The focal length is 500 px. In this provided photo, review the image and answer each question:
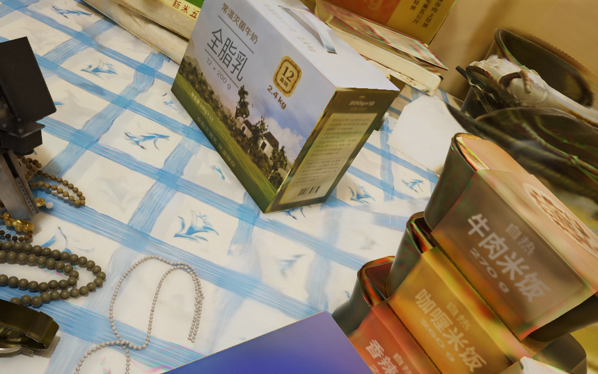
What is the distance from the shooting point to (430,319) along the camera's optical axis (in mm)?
470

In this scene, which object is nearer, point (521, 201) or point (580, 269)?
point (580, 269)

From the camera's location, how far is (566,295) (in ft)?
1.239

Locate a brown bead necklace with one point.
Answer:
(63,182)

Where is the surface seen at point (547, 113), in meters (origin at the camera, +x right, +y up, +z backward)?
(0.514, 0.153, -1.043)

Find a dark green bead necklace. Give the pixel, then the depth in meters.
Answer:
[52, 283], 0.449 meters

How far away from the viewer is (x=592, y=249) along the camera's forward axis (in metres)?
0.419

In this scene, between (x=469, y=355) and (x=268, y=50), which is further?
(x=268, y=50)

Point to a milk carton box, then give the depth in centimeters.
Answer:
(259,60), 64.6 centimeters

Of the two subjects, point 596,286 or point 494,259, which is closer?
point 596,286

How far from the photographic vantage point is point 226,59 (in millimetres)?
693

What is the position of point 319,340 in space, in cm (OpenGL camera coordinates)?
(0.6, -4.7, -15.5)

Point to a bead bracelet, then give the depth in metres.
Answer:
(19, 226), 0.479 metres

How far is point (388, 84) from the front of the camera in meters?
0.646

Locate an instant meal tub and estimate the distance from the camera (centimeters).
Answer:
(478, 224), 43.0 centimeters

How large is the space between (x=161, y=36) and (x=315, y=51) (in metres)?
0.354

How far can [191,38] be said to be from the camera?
2.439 feet

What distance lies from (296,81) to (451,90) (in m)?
1.024

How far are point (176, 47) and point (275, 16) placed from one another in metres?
0.267

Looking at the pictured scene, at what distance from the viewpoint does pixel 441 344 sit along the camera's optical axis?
467mm

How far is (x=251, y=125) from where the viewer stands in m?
0.670

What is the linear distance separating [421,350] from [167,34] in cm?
64.6
